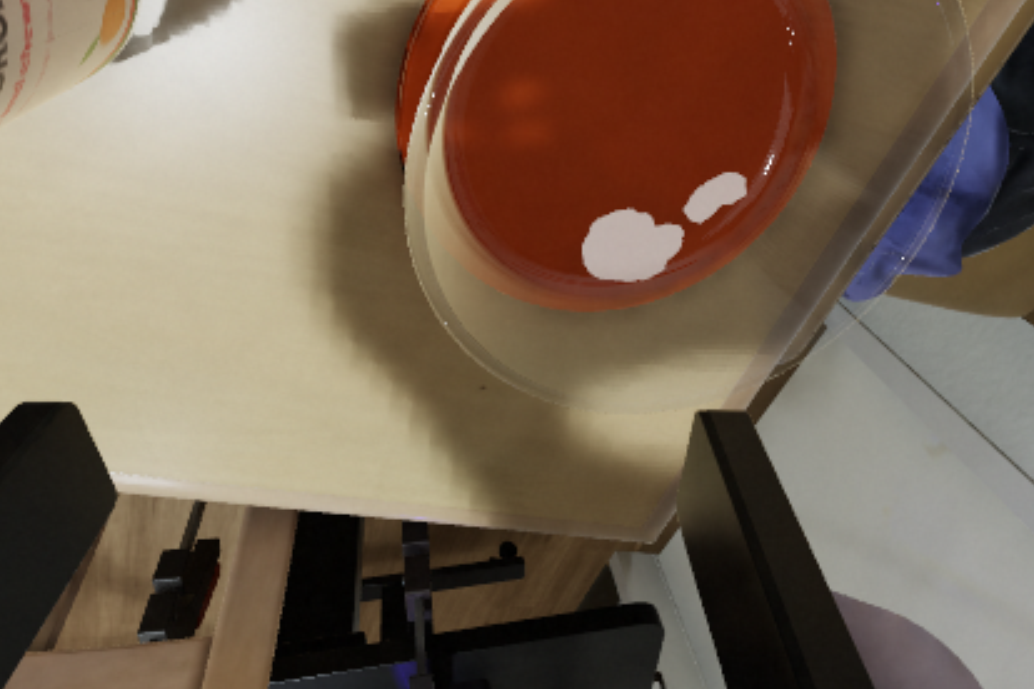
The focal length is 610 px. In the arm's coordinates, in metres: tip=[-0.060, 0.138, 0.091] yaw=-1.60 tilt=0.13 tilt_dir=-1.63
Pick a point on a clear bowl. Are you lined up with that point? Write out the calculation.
Clear bowl: at (625, 148)
Where the gripper would land: (400, 138)
Offset right in the picture ≈ 0.077 m
Offset up in the picture ≈ -0.005 m
Picture right, in the arm's axes = (cos(yaw), sin(yaw)) = (cos(-1.60), sin(-1.60)) = (-0.029, -1.000)
Picture up, in the arm's axes = (-sin(yaw), cos(yaw)) = (1.000, -0.029)
Move = offset right × picture right + offset up × picture up = 0.077 × (-0.029, -1.000) + (-0.005) × (1.000, -0.029) = (-0.007, -0.077) m
Goal = tip + move = (-0.060, 0.138) + (-0.007, -0.077) = (-0.067, 0.061) m
Distance to move = √((-0.007)² + (-0.077)²) = 0.077 m
Lined up (within 0.02 m)? 0.077 ≥ 0.02, so no
